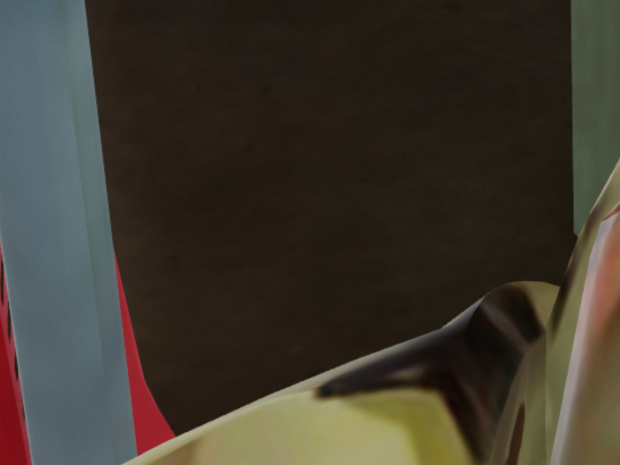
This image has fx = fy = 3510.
Along the viewing direction, how far away is pixel (577, 35)?
Answer: Roughly 1084 mm.
What's the depth to pixel (28, 137)?
Answer: Roughly 726 mm.
What depth does the camera see pixel (0, 65) at?
Answer: Roughly 716 mm.
Find the real distance, not the image one, between pixel (575, 95) and pixel (577, 35).
Answer: Roughly 24 mm.
How much greater is the camera distance to pixel (575, 95) than to pixel (333, 419)?
Answer: Roughly 550 mm.
